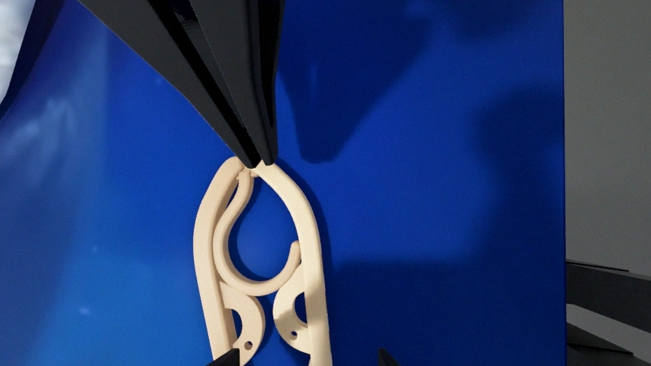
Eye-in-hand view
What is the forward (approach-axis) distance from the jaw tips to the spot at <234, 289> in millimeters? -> 20
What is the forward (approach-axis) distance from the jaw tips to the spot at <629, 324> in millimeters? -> 100
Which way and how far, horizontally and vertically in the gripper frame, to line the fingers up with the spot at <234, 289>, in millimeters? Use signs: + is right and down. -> (-43, -22)
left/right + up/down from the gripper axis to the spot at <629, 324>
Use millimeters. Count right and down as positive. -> (289, 57)
